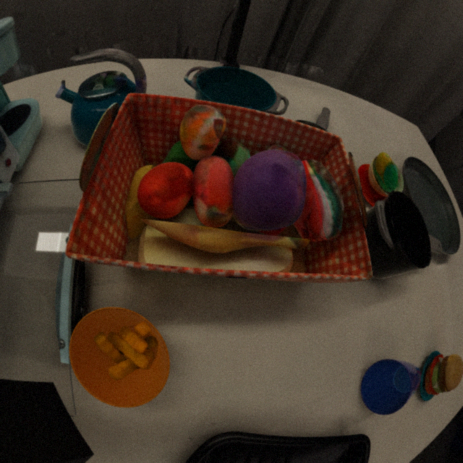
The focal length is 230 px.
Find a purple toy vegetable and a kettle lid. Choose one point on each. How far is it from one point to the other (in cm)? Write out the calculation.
Purple toy vegetable: pixel (273, 179), depth ~ 17.4 cm
Kettle lid: pixel (108, 79), depth ~ 23.1 cm
Gap in the image plane ~ 25.7 cm
Depth gap = 23.1 - 17.4 = 5.7 cm
Total distance = sqrt(gap in the image plane**2 + depth gap**2) = sqrt(25.7**2 + 5.7**2) = 26.3 cm
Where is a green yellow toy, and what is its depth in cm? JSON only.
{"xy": [388, 171], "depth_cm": 32.0}
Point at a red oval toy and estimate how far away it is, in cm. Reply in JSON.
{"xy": [207, 200], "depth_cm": 20.0}
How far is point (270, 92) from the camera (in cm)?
29.4
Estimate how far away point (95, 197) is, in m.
0.164
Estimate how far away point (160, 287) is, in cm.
23.4
